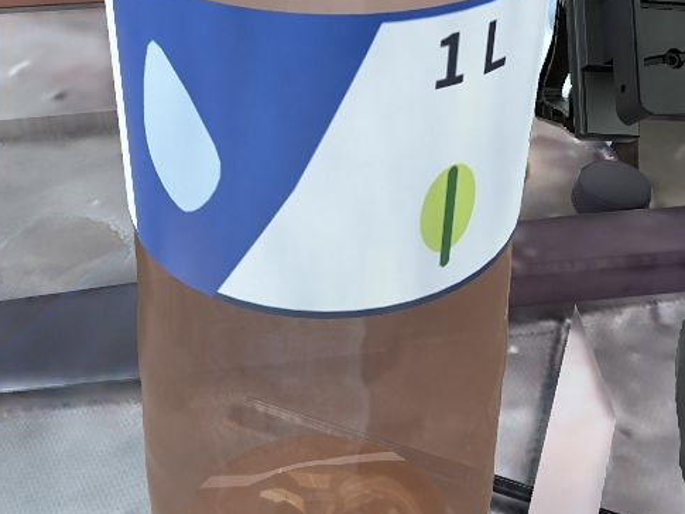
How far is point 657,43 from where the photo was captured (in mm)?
269

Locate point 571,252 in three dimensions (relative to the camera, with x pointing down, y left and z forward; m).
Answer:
(-0.002, -0.081, 0.343)

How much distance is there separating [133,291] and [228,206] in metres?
0.207

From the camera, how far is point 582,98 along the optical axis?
29.3 centimetres

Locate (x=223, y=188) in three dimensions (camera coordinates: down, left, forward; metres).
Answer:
(-0.010, 0.017, 0.137)

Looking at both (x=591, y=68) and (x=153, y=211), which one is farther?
(x=591, y=68)

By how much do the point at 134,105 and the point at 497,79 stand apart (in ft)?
0.173

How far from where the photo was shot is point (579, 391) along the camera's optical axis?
312 mm

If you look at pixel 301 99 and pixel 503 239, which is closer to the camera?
pixel 301 99

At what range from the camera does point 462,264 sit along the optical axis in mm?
152

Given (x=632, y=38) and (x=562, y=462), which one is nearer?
(x=632, y=38)

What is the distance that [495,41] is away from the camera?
5.09 inches

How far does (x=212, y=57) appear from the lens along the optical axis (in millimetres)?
125

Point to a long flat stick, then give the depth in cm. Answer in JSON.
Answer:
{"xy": [572, 415], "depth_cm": 30.5}

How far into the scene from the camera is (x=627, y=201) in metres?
0.380

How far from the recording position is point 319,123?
12.7 cm

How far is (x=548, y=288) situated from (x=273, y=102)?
0.235 m
